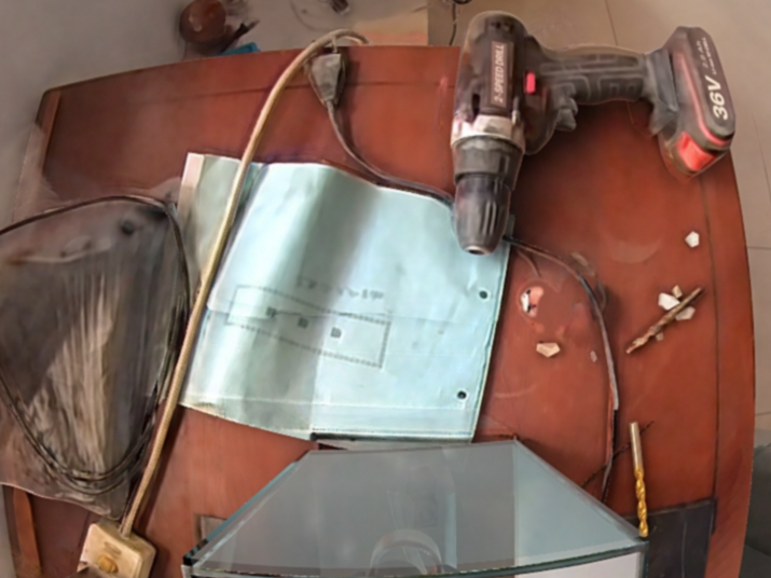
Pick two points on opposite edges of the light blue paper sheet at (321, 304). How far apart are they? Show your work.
Physical size ≈ 20.2 cm
Endpoints: (216, 275), (490, 352)
Size in the image = √((490 - 216)² + (352 - 275)²) = 285 px
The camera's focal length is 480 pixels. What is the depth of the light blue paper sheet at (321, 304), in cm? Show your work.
Distance = focal length × physical size / size in the image = 480 × 20.2 / 285 = 34.0 cm
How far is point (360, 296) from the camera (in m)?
0.334
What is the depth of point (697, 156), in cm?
30.5
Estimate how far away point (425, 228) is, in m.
0.341
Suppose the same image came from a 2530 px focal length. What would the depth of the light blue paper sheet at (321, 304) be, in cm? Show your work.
Distance = focal length × physical size / size in the image = 2530 × 20.2 / 285 = 179.3 cm
